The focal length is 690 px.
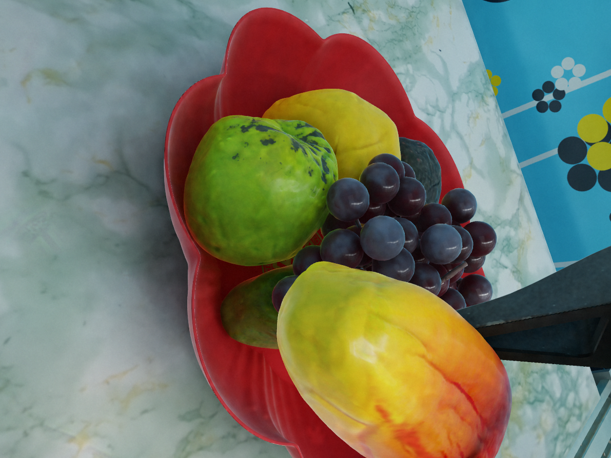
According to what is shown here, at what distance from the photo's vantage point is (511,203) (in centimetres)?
63.5

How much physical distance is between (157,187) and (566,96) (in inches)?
19.94

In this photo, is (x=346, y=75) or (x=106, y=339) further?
(x=346, y=75)

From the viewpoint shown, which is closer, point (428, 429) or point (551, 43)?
point (428, 429)

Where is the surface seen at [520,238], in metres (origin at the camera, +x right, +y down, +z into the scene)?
(0.197, 0.009, 0.630)

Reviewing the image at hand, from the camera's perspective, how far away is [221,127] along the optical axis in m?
0.281

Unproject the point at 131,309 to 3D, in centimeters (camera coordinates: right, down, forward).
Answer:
(-7.5, 3.5, 29.5)

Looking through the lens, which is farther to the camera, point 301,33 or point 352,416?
point 301,33

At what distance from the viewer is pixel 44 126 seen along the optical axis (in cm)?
28.6

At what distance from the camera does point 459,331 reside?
176 millimetres

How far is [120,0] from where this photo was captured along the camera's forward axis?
0.335 metres

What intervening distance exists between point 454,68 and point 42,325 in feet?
1.508

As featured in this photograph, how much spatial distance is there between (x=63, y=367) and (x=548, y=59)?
1.929 feet

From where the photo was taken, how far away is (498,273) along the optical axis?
57.7 centimetres

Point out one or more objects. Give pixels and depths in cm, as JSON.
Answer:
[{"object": "green fruit", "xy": [262, 174], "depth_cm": 26.7}]

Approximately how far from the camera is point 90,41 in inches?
12.39

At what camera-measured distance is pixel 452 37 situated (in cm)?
62.8

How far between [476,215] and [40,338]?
39.9 cm
